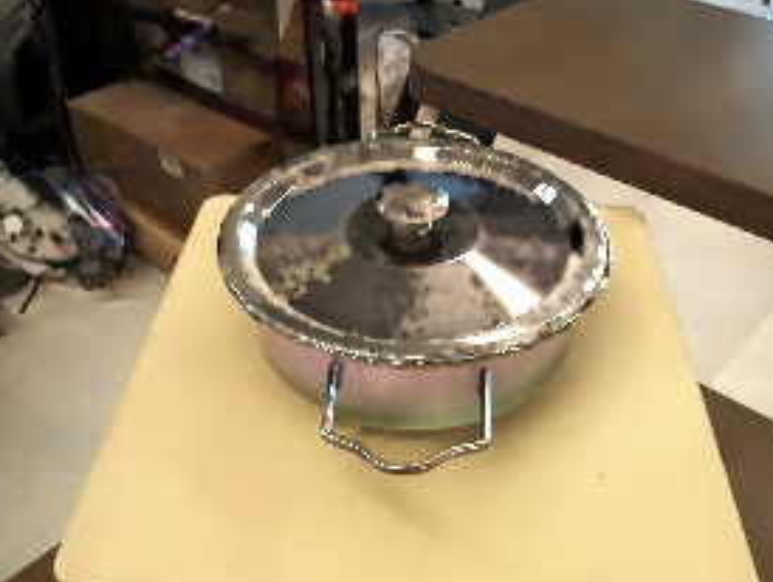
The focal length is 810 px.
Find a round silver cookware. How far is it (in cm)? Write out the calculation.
Position in the image: (421, 218)
Endpoints: (217, 248), (606, 248)
Apparent span = 606 - 217 = 389 px
Physical span ≈ 9.7 cm
Depth = focal length × physical span / apparent span = 810 × 9.7 / 389 = 20.2 cm
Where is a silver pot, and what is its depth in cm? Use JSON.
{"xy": [373, 382], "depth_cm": 18.4}
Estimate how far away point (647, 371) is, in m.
0.214
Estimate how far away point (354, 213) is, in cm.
21.4
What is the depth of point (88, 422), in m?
1.323
